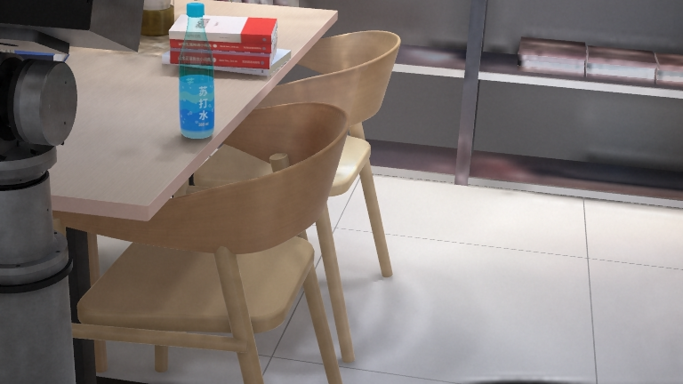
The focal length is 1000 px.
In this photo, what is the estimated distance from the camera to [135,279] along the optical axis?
74.60 inches

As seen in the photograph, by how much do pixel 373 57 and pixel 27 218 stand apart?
1446 mm

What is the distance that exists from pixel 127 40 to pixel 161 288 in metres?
0.69

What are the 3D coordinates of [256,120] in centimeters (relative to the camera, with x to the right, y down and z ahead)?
(-17.8, -15.0, 208.6)

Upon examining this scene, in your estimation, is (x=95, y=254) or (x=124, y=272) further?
(x=95, y=254)

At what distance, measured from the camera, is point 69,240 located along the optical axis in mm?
1960

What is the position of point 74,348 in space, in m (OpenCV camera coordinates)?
(-0.551, 0.322, 2.056)

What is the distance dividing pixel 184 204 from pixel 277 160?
0.43m

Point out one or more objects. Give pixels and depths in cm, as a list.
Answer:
- paperback (265, 47): 205.4 cm
- water bottle (199, 106): 168.6 cm
- chair (196, 269): 194.1 cm

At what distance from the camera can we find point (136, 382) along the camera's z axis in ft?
7.55

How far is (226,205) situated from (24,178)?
1.387 feet

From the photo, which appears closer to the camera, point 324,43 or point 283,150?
point 283,150

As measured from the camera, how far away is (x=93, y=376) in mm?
2131

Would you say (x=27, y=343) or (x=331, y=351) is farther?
(x=331, y=351)

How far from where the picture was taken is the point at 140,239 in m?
1.67

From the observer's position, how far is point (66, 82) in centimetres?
128.1

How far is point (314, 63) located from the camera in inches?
106.68

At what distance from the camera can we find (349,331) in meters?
2.43
